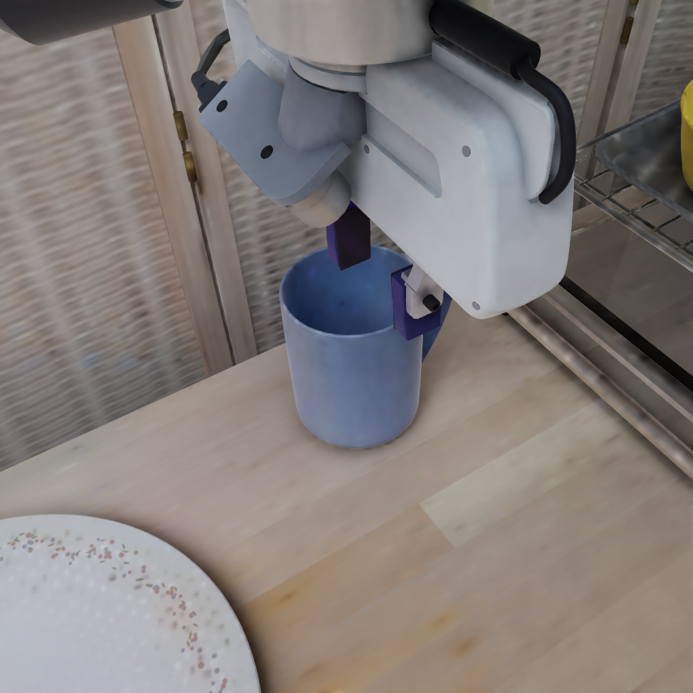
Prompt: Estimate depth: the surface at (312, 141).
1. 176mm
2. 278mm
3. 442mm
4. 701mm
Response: 2

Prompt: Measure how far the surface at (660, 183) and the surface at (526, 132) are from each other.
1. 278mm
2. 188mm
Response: 1

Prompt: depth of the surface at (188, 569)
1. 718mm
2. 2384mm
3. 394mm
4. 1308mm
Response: 3

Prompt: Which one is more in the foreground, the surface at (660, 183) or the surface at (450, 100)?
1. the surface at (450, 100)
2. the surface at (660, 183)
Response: 1

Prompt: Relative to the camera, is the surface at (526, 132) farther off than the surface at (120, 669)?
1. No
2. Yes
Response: 1

